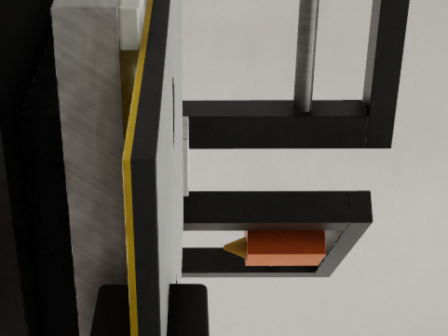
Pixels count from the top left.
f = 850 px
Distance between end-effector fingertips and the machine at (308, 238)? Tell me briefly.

Close to 23.1cm.

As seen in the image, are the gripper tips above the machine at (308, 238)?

No.

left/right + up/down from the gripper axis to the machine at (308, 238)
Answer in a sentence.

Move the gripper 5.6cm right and 12.0cm down.

